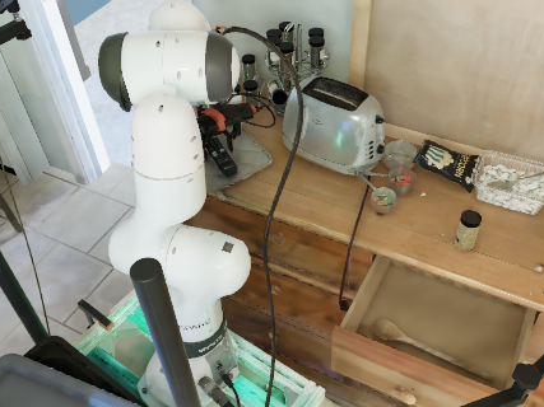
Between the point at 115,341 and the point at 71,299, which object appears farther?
the point at 71,299

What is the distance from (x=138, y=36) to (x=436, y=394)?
948 millimetres

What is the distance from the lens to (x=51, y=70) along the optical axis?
2.42m

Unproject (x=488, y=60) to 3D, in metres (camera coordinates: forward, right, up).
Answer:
(1.362, 0.504, 0.333)

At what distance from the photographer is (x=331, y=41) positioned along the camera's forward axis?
1635 mm

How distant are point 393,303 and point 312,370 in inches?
23.14

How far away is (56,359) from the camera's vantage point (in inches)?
44.55

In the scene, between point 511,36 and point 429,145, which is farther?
point 429,145

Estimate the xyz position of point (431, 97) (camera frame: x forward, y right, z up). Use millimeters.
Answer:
(1493, 405, 271)

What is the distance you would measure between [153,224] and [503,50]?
89.9 centimetres

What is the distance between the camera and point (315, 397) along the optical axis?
47.18 inches

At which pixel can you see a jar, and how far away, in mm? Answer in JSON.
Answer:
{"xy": [468, 234], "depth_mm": 1288}

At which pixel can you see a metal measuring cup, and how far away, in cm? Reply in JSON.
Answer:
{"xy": [387, 192], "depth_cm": 144.6}

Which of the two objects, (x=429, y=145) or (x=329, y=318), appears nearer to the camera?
(x=429, y=145)

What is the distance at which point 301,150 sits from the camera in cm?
155.1

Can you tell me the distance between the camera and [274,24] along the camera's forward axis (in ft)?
5.56

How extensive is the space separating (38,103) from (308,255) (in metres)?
1.65

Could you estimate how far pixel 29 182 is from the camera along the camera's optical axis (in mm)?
2882

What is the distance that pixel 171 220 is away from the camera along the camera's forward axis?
0.93 meters

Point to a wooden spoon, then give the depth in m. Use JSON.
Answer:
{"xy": [390, 328], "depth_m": 1.468}
